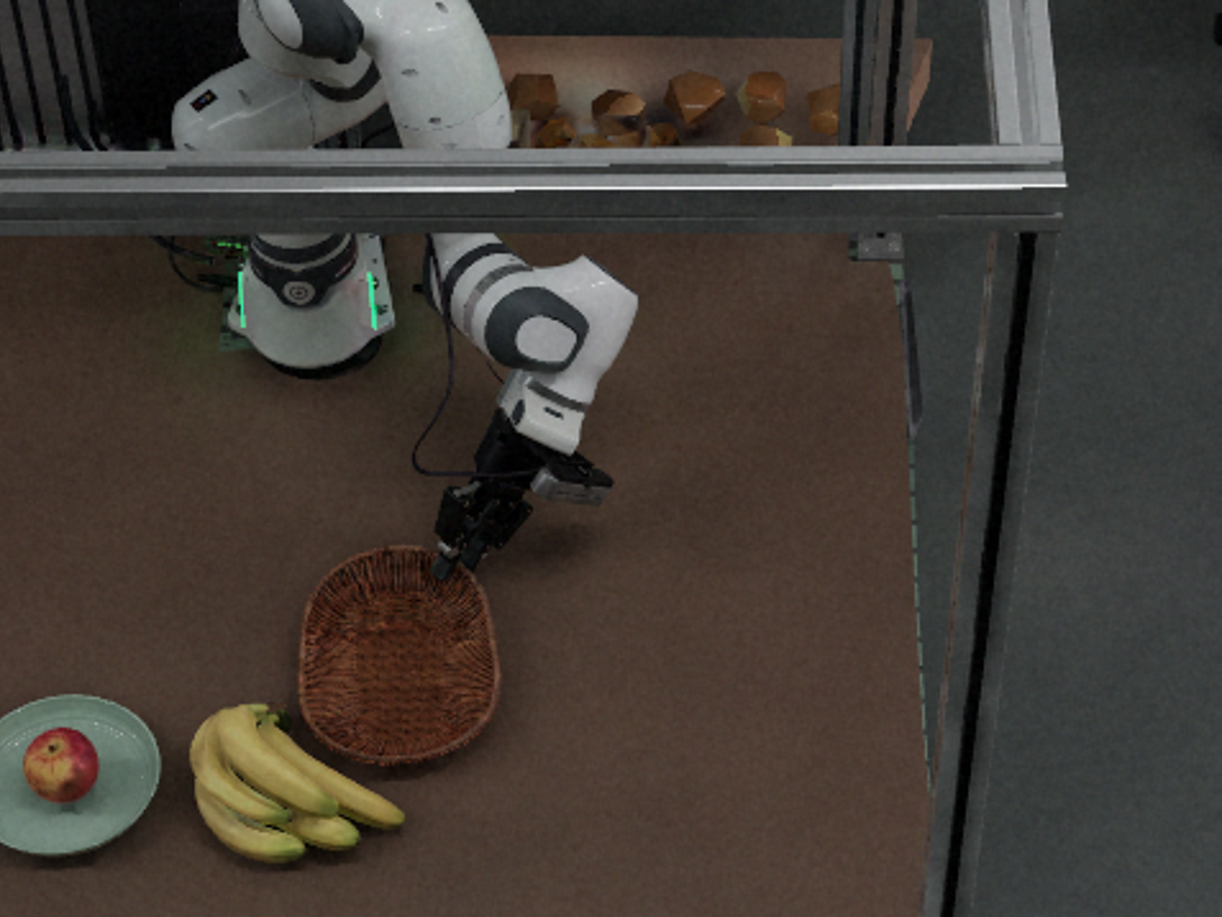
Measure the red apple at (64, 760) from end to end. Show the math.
Actual size ≈ 7.5 cm
Edges: (34, 791), (88, 737)
Apparent size = sqrt((88 - 34)^2 + (791 - 737)^2) = 76 px
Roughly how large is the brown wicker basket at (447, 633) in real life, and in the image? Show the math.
Actual size ≈ 20.5 cm
Edges: (297, 663), (496, 645)
Apparent size = sqrt((496 - 297)^2 + (663 - 645)^2) = 200 px
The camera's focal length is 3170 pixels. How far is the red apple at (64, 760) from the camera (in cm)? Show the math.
Depth = focal length * actual size / apparent size = 3170 * 7.5 / 76 = 312.8 cm
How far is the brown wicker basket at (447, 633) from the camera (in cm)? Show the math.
Depth = focal length * actual size / apparent size = 3170 * 20.5 / 200 = 324.9 cm
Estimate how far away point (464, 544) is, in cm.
327.5
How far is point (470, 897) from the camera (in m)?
3.093
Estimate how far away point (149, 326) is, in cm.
361.9
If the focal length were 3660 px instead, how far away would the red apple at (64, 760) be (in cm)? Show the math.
Depth = focal length * actual size / apparent size = 3660 * 7.5 / 76 = 361.2 cm
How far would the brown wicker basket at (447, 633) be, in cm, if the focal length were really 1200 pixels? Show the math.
Depth = focal length * actual size / apparent size = 1200 * 20.5 / 200 = 123.0 cm
